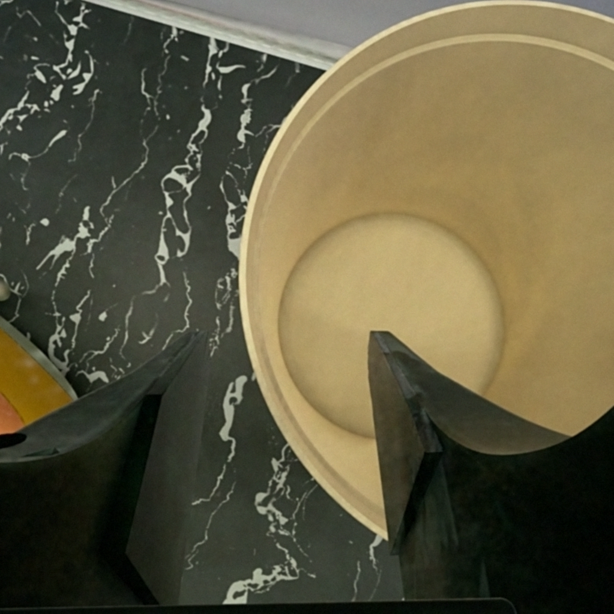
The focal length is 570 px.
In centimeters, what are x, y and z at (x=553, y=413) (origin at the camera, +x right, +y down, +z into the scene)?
(15.8, 6.8, 36.4)

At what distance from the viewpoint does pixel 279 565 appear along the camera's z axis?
1.466 feet

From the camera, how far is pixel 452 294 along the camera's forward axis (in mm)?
480

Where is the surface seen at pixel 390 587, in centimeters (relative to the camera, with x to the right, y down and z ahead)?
(6.7, 22.5, 45.2)

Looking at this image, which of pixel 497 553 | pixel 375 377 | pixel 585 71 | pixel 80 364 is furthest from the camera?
pixel 80 364

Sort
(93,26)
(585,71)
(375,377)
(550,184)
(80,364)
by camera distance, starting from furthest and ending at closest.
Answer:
1. (93,26)
2. (80,364)
3. (550,184)
4. (585,71)
5. (375,377)

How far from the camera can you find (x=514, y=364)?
44.5 centimetres

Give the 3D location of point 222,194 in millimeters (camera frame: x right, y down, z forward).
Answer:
(-71, -94, 475)

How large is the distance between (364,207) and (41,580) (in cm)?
41.2

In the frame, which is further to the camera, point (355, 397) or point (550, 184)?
point (355, 397)

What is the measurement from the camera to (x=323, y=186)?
0.35m

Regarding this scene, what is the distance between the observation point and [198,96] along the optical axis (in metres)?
0.48

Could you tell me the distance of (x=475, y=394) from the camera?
98mm

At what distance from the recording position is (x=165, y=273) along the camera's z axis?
1.523 ft

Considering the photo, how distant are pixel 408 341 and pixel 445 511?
39.6 cm

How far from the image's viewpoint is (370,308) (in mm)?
473

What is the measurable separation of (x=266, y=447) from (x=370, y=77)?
30.4cm

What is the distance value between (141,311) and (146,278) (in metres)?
0.03

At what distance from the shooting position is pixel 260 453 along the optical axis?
455 millimetres

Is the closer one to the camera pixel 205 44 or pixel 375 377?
pixel 375 377

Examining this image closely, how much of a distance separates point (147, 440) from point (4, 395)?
0.22m

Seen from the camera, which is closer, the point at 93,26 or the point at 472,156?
the point at 472,156

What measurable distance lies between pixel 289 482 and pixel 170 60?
0.37 m
